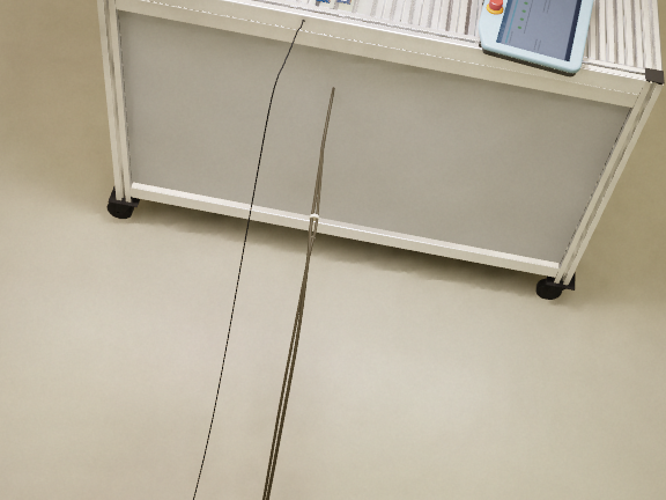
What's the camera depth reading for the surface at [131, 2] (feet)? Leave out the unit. 7.1
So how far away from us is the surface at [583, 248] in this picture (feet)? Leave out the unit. 8.3
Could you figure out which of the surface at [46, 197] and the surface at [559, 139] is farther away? surface at [46, 197]
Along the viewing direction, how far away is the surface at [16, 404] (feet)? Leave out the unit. 7.8
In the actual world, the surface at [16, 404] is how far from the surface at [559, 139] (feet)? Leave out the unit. 4.6
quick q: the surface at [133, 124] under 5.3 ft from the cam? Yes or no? no
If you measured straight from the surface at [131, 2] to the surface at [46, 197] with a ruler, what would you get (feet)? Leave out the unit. 2.6
